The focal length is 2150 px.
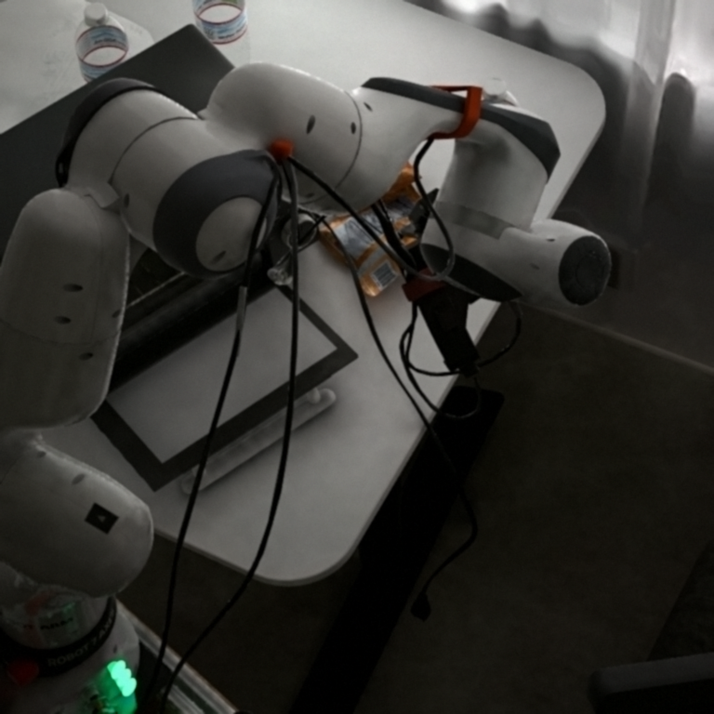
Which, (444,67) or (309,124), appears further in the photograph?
(444,67)

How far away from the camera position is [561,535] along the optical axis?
10.316 feet

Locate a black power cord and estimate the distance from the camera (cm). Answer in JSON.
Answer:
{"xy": [423, 612], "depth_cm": 268.4}

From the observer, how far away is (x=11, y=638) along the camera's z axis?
204.7 cm

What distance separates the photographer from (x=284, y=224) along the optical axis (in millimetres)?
2448

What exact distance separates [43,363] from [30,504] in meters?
0.140

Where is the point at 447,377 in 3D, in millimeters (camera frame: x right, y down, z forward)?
(102, 24, 2420)

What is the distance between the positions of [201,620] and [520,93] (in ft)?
3.081

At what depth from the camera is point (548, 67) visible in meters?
2.659

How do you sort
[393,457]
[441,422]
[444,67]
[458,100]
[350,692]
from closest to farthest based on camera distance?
1. [458,100]
2. [393,457]
3. [444,67]
4. [350,692]
5. [441,422]

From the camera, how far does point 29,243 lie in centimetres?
174.9

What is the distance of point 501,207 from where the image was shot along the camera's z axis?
2.046 meters

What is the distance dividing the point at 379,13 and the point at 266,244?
1.392ft

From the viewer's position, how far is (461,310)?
86.84 inches

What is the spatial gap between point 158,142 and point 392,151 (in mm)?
239

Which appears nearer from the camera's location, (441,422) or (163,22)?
(163,22)

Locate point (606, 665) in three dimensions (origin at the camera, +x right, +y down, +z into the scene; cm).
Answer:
(35.2, 43.5, 303.0)

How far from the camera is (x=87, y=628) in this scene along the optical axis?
2.043m
